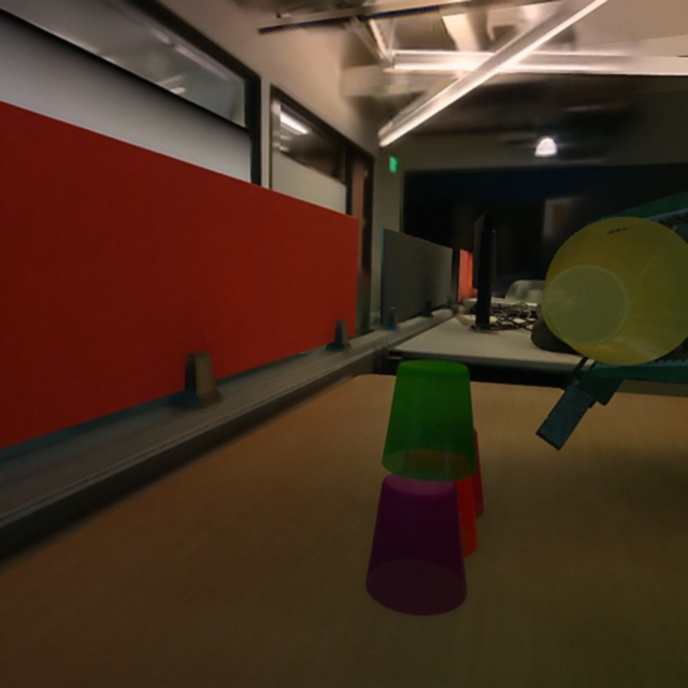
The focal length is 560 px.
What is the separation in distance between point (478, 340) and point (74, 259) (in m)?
1.556

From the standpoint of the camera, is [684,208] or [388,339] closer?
[684,208]

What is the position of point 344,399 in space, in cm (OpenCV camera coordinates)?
(0.1, 10.5, 105.5)

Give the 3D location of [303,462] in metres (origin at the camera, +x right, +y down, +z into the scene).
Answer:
(-0.051, 0.149, 0.700)

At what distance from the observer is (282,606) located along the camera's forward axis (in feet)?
1.307

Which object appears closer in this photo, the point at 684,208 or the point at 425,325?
the point at 684,208

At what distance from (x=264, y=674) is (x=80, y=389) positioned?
38.2 cm

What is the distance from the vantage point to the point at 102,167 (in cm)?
60.0

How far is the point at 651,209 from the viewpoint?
0.290m

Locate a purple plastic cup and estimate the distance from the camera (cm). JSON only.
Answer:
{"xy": [404, 575], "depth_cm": 39.2}

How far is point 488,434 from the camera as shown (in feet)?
2.742

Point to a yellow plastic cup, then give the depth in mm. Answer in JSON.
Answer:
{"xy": [587, 300], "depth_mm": 369}

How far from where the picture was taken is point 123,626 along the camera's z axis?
0.374 meters

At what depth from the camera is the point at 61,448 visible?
582 millimetres

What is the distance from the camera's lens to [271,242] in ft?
3.252

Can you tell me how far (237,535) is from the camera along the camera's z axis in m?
0.504

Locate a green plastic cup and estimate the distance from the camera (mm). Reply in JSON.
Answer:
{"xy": [447, 450], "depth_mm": 417}

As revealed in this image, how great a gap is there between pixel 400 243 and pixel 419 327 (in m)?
0.367

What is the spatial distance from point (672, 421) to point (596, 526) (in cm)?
49.9

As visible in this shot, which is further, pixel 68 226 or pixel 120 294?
pixel 120 294
